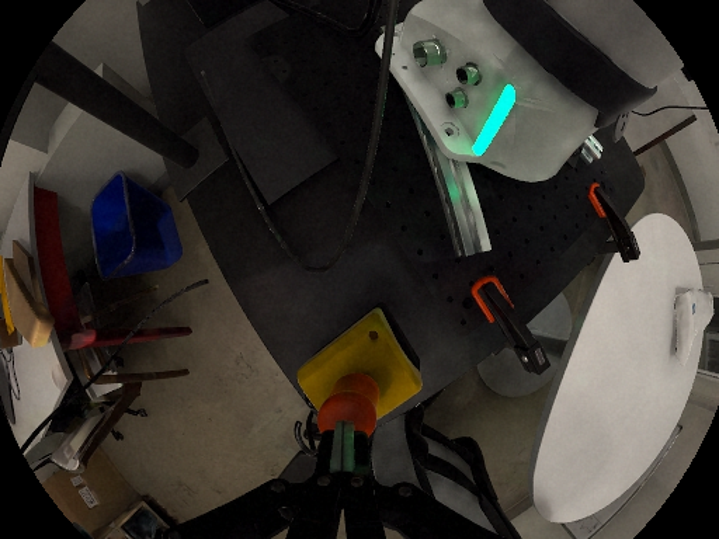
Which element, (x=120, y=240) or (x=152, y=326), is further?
(x=152, y=326)

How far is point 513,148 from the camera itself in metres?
0.161

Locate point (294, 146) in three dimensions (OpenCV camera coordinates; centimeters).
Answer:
(-6.4, -12.1, 23.7)

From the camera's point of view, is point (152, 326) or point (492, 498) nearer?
point (492, 498)

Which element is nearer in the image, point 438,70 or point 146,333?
point 438,70

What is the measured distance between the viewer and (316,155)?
0.236m

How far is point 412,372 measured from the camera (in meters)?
0.181

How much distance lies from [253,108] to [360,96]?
0.118 meters

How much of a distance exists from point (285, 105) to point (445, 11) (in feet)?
0.607

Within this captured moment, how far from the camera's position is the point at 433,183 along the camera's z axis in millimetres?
228

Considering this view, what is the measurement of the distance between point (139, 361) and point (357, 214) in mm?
1603

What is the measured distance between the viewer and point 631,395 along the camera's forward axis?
0.327 m

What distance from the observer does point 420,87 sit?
7.47 inches

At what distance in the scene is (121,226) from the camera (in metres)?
0.871

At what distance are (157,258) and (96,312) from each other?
0.356 meters

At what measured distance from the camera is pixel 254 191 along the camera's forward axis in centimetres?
23.8

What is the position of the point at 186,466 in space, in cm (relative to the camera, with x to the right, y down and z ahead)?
(-104.2, 118.6, 103.2)

